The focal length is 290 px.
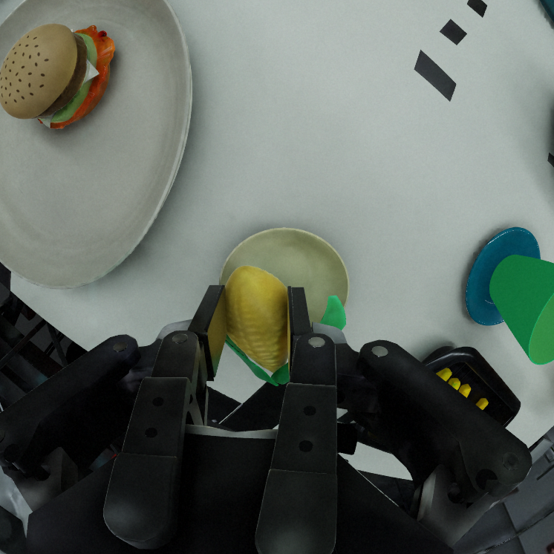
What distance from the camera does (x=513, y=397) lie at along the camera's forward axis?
0.802 ft

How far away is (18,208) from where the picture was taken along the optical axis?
0.18m

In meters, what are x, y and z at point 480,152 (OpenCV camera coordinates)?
(0.159, -0.097, 0.168)

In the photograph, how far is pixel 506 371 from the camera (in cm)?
26.4

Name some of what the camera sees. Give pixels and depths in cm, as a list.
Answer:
- toy corn [248, 316]: 11.7 cm
- toy hamburger [35, 88]: 9.6 cm

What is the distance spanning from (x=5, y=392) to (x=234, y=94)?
430 mm

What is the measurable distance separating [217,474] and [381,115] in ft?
0.68

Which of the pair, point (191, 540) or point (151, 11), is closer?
point (191, 540)

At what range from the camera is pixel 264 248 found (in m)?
0.20

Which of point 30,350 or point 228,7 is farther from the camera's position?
point 30,350

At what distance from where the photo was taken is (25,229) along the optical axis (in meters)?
0.19

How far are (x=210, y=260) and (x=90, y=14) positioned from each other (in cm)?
22.9

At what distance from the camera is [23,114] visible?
0.350 feet

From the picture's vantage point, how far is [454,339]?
23.9 cm

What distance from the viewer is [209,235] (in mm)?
200

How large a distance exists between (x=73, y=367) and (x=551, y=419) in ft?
2.41

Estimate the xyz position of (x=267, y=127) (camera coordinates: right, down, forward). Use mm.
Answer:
(-6, -98, 169)
